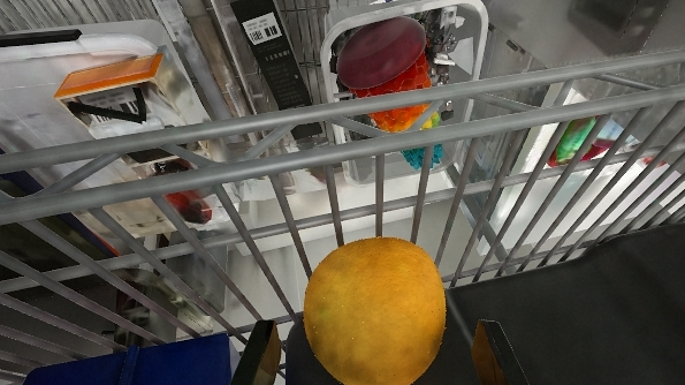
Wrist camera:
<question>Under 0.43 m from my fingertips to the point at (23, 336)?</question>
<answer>yes</answer>
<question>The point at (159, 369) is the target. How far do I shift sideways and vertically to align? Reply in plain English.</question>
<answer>Centering the claw on the point at (159, 369) means moving it 0.119 m left and 0.055 m down.</answer>
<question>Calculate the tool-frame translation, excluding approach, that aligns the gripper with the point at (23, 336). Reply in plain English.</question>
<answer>The in-plane displacement from the gripper axis to the point at (23, 336) amounts to 0.170 m left and 0.021 m down.</answer>
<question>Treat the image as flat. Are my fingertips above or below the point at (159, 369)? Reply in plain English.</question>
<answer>In the image, the fingertips are above the point at (159, 369).</answer>
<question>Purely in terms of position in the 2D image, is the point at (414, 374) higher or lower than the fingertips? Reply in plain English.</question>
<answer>The point at (414, 374) is lower in the 2D image.</answer>
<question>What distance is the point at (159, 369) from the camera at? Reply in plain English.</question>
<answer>The depth of the point at (159, 369) is 0.171 m.</answer>
